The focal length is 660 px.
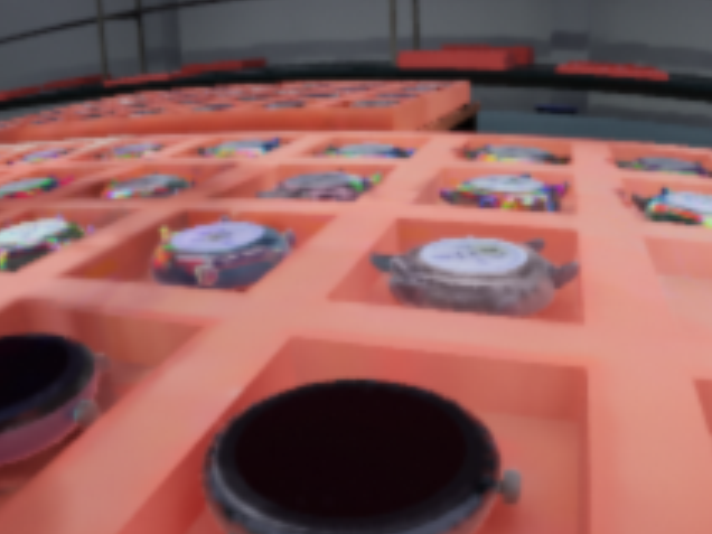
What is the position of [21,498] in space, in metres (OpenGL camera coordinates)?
(-0.046, -0.031, -0.077)

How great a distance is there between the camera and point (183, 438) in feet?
0.301

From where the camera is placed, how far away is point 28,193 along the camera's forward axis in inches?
11.38

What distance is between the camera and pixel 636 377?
0.104m

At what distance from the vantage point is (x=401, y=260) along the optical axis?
0.166 metres

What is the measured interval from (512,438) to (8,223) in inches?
8.19

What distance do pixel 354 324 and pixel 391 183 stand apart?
12.9cm

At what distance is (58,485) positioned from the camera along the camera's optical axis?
80 mm

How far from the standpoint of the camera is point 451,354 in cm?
11.5

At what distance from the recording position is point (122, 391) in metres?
0.127

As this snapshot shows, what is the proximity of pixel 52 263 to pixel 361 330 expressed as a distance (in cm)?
10.1

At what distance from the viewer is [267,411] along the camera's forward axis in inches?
3.89

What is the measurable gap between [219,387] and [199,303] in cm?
3.9

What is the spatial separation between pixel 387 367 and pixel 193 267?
0.249 feet

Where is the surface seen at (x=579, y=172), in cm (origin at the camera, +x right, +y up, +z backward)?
(9.3, 4.0, -26.3)

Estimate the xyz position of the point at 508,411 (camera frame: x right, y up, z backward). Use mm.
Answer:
(28, -26, -115)

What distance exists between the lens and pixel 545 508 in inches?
3.55
